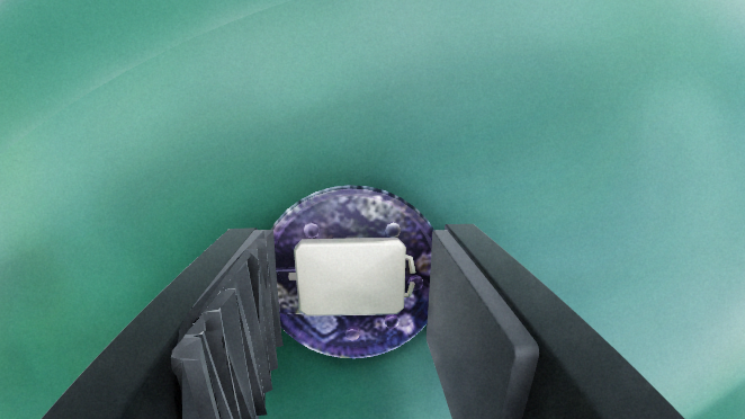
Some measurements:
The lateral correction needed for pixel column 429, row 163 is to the right.
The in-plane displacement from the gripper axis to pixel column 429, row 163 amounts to 18 mm right and 26 mm up.
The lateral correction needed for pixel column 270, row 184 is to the left.
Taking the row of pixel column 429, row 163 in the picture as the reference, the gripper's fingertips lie below it.
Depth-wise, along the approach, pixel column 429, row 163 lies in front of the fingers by 12 mm.
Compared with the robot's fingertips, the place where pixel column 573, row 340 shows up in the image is lower.
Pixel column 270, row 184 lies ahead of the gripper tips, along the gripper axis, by 12 mm.
